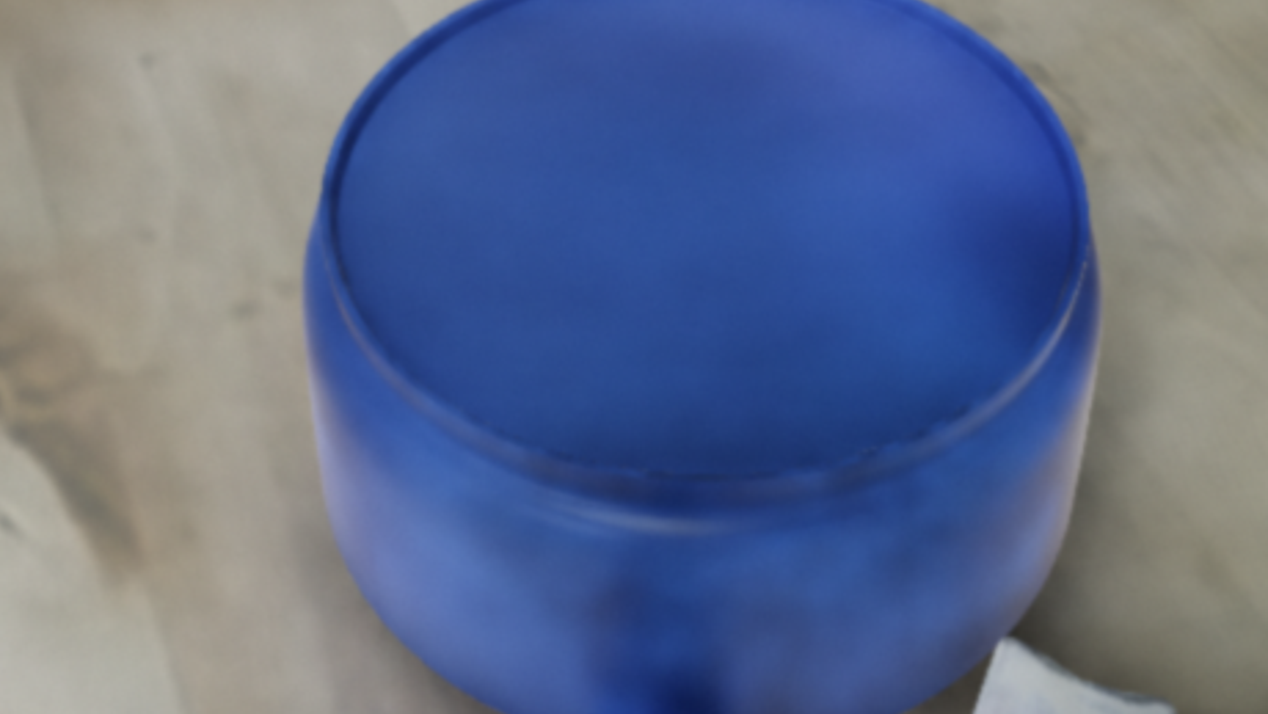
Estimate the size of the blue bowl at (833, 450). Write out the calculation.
Physical size ≈ 10.9 cm
Edges: (363, 596), (1041, 96)
Apparent size = sqrt((1041 - 363)^2 + (596 - 96)^2) = 842 px
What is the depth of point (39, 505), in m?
0.235
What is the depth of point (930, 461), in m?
0.189
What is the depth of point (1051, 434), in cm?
20.0
